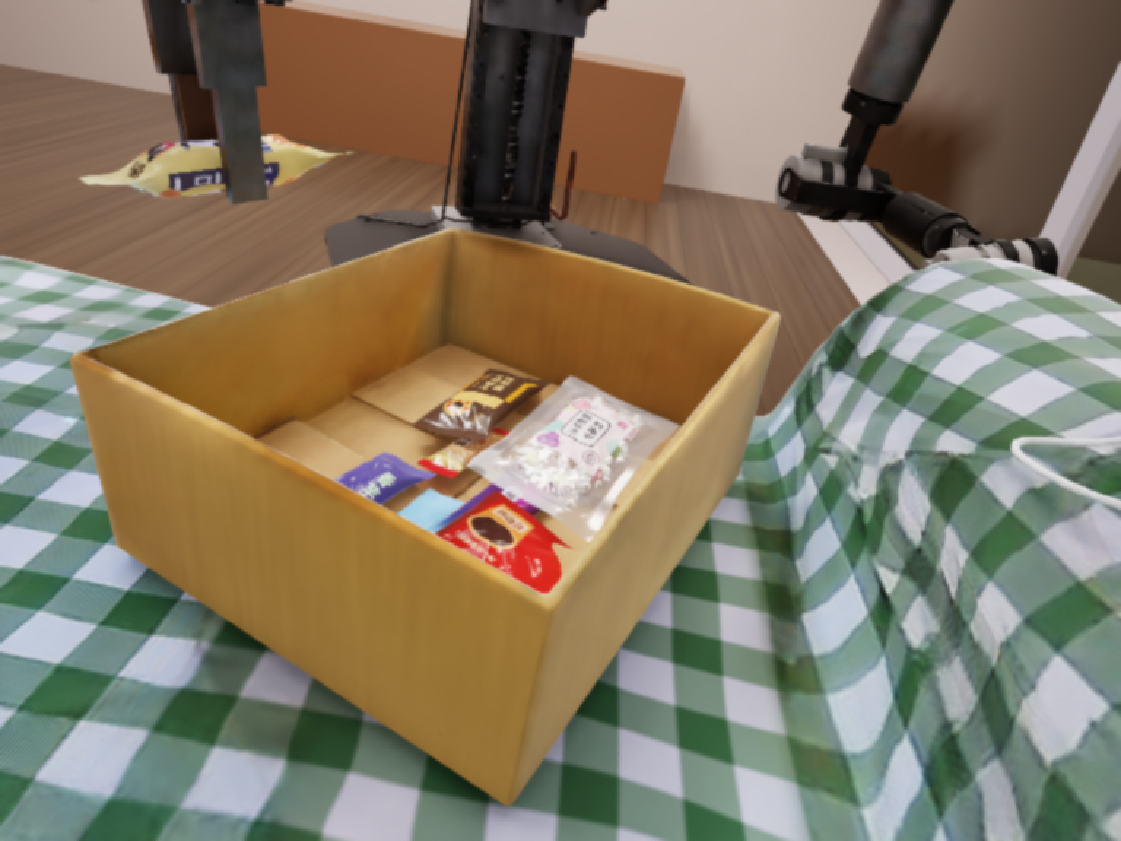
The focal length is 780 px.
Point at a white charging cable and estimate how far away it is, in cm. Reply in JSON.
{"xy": [1028, 463], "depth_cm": 31.6}
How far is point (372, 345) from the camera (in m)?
0.56
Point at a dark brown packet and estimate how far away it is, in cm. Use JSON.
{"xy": [492, 389], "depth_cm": 54.3}
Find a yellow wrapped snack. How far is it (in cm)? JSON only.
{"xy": [177, 167], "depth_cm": 32.7}
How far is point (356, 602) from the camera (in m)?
0.32
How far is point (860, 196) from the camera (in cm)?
110.3
